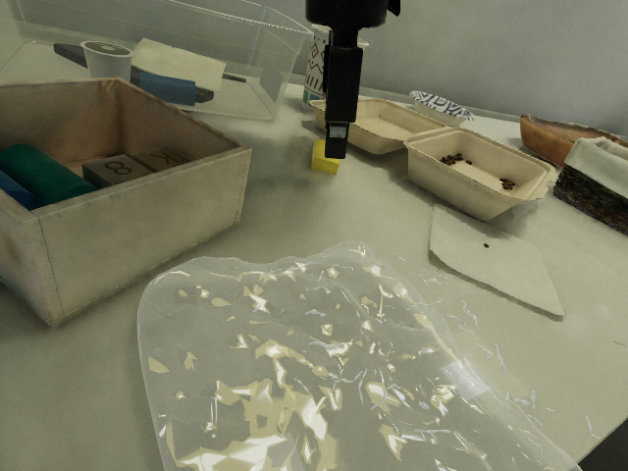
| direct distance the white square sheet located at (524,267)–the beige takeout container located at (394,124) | 14.8 inches. |
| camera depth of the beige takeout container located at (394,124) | 24.1 inches. |
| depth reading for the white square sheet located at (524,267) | 12.8 inches. |
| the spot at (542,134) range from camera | 28.0 inches. |
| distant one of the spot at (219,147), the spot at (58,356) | The spot at (219,147). |
